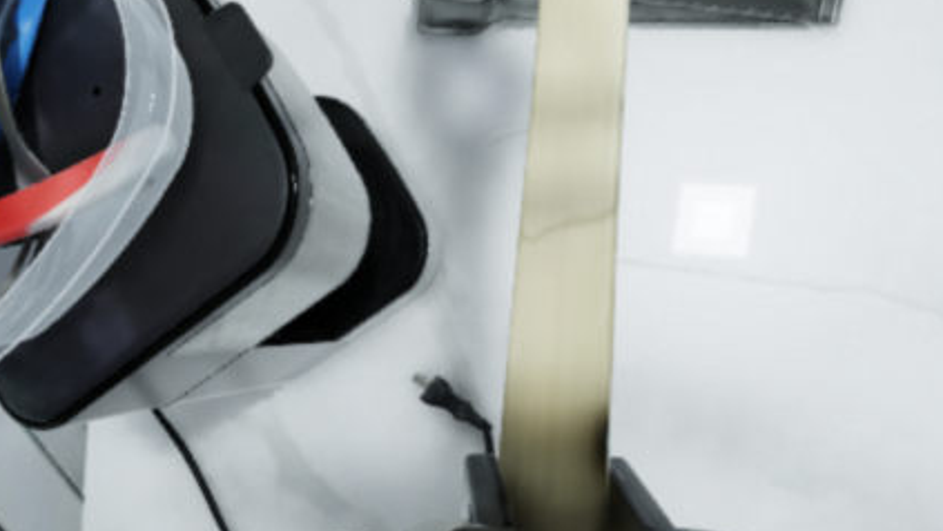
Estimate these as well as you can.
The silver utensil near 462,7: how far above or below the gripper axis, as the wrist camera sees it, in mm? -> 154 mm up
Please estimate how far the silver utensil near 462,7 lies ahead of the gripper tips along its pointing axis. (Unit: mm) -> Approximately 388 mm
